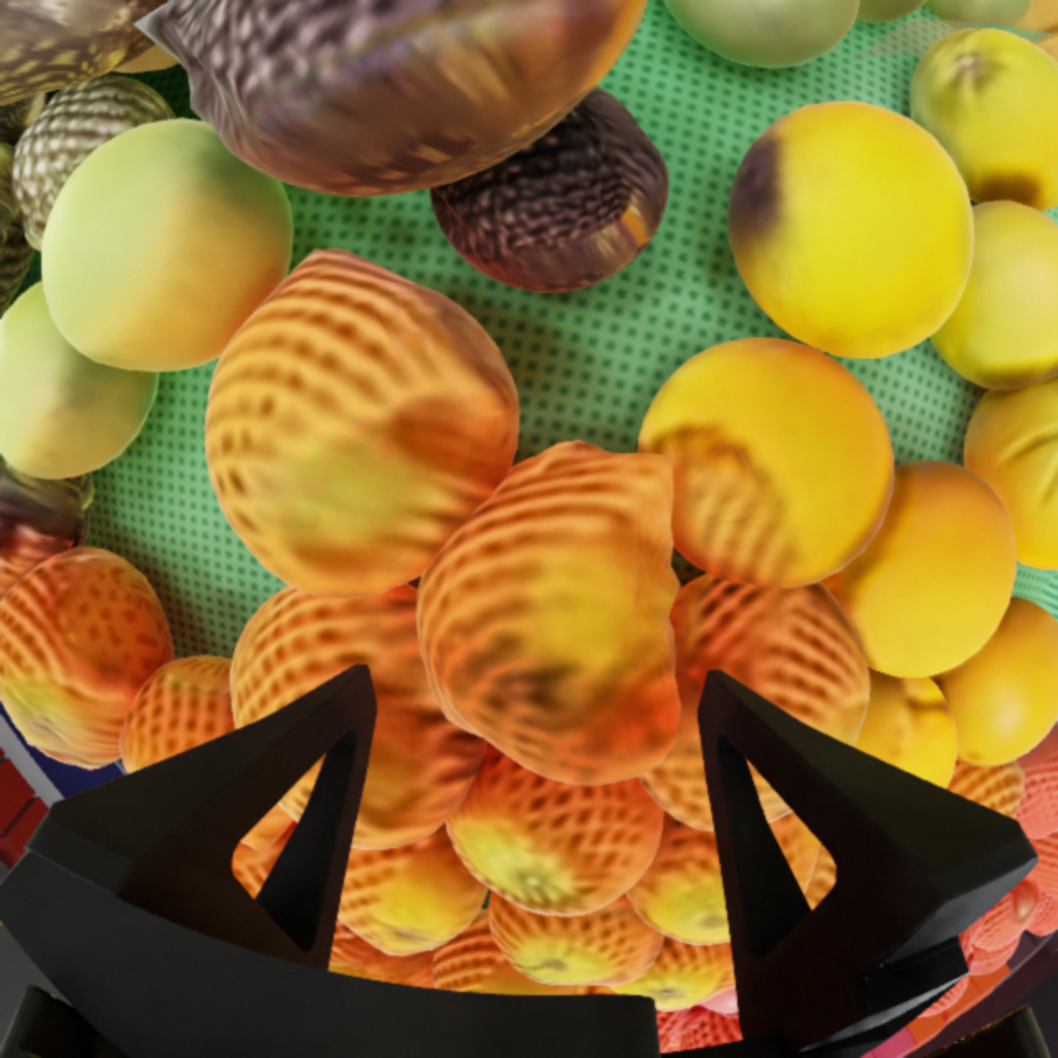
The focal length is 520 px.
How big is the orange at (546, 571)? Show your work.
True span ≈ 7.8 cm
Edges: (545, 449), (550, 778)
Span in pixels = √((550 − 545)² + (778 − 449)²) = 329 px
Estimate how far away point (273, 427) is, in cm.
9.1
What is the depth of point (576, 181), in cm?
10.0
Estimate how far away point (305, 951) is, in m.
0.066
